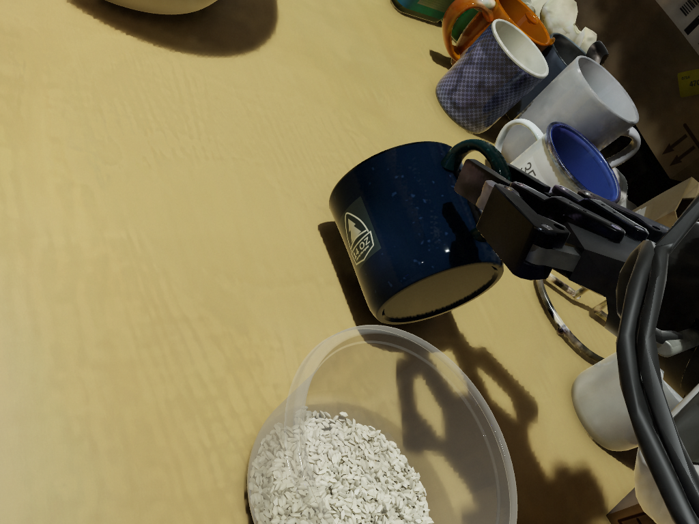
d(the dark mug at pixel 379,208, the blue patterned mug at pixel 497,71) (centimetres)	31
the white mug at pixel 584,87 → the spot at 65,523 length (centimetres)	58
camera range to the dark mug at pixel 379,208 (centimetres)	43
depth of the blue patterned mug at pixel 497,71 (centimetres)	67
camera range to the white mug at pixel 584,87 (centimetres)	65
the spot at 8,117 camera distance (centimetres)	39
